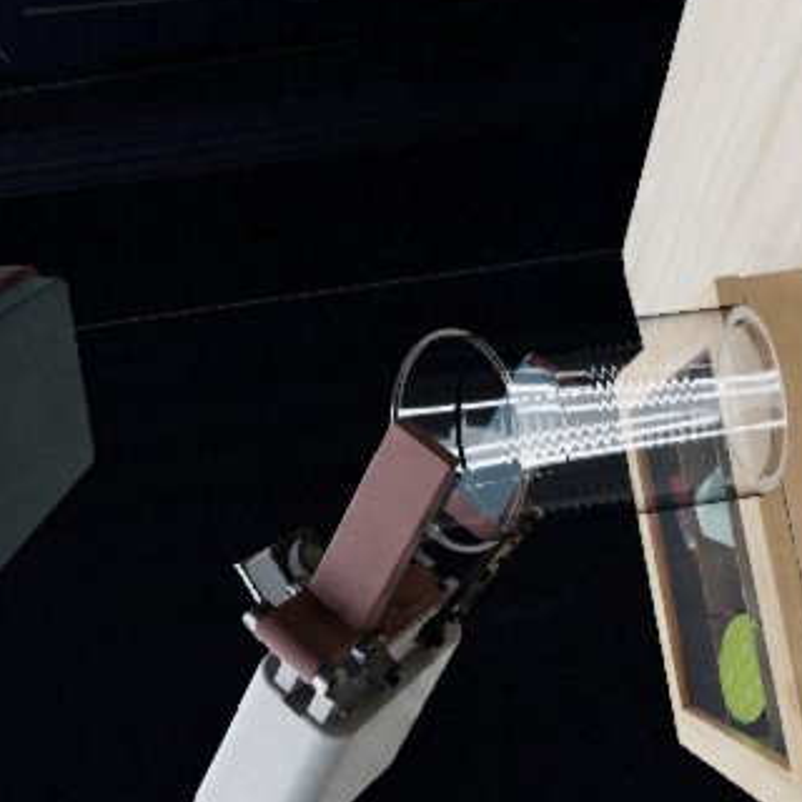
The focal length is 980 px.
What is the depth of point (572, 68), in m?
1.872
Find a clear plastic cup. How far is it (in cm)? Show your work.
Pixel: (535, 442)
Edges: (443, 444), (781, 375)
Apparent span = √((781 - 443)² + (444 - 375)²) = 345 px
Real span ≈ 9.4 cm
Distance = focal length × real span / apparent span = 980 × 9.4 / 345 = 26.7 cm
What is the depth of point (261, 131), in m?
1.810
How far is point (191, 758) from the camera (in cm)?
182.2
